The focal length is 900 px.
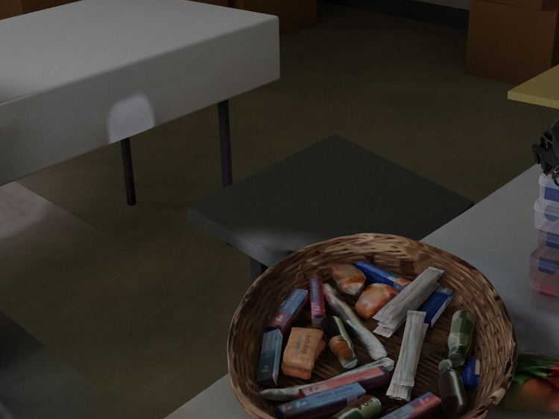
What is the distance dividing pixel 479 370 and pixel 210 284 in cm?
167.2

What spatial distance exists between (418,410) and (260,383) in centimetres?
19.8

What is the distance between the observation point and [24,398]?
89.12 inches

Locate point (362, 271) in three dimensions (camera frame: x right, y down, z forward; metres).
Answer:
(0.126, 0.095, 1.376)

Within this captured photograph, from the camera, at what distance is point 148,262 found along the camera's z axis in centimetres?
289.7

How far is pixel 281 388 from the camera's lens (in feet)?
3.75

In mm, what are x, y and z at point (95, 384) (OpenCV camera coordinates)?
(-475, 452, 2312)

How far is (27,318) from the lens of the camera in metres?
2.60

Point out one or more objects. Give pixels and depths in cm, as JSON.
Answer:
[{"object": "blue toothpaste carton", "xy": [433, 305], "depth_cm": 128.2}, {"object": "small green bottle", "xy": [463, 326], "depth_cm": 121.6}, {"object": "packed clear tub", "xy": [558, 276], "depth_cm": 128.5}]

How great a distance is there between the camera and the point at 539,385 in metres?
1.09

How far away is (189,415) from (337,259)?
1.279 feet

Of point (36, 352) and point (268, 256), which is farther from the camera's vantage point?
point (36, 352)

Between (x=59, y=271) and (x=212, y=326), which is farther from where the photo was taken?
(x=59, y=271)

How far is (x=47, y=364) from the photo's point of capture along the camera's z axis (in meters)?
2.40

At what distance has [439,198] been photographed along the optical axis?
1830 millimetres

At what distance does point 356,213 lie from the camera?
5.822 ft

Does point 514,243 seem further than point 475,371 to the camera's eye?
Yes

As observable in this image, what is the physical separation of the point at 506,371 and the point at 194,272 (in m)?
1.84
